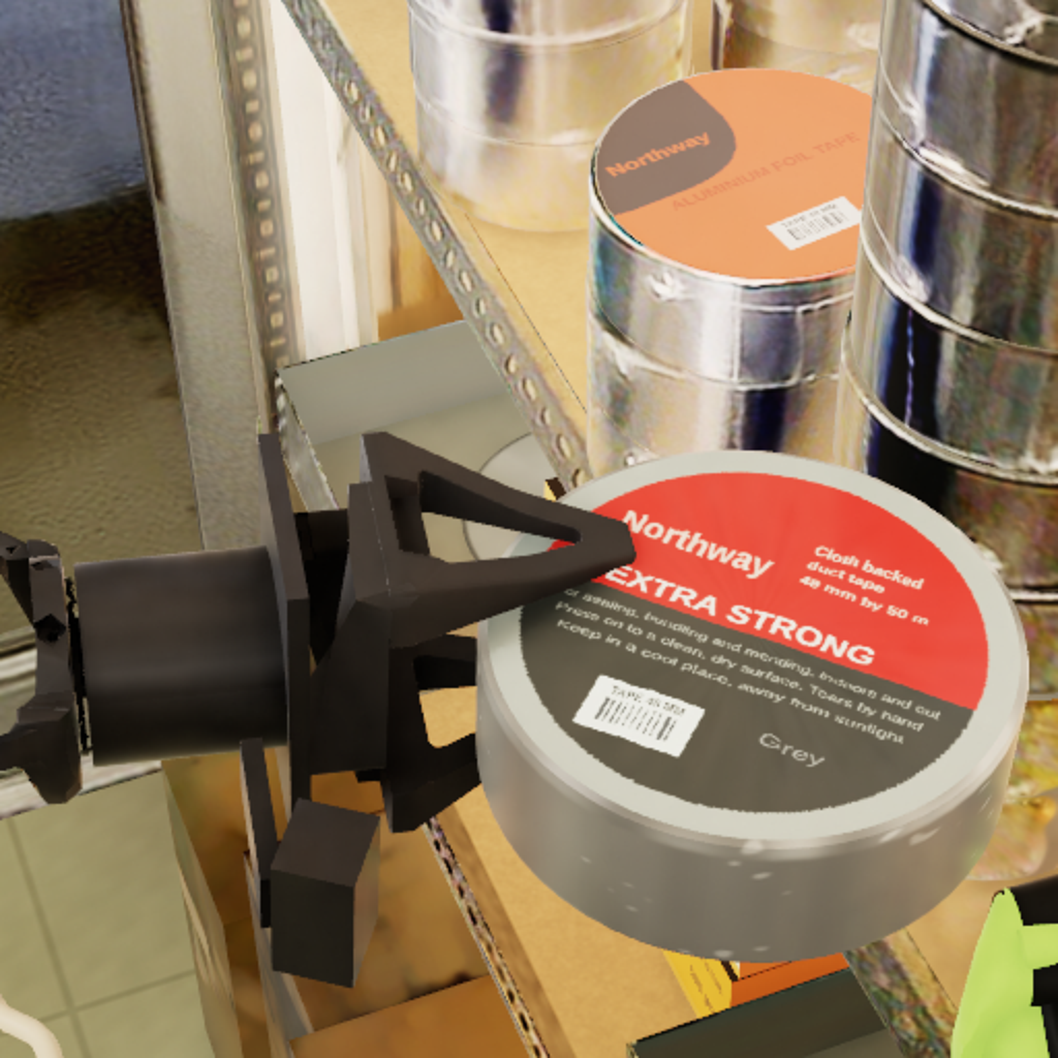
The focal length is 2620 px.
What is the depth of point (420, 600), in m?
0.693
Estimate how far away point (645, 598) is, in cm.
72.5
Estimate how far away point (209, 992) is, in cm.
214.2
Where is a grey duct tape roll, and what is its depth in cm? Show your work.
Location: (808, 641)
Edges: (475, 706), (1024, 706)
Apparent size = 1024 - 475 = 549 px
True size ≈ 14.6 cm
Distance from the camera = focal length · true size / apparent size = 2620 · 14.6 / 549 = 69.7 cm
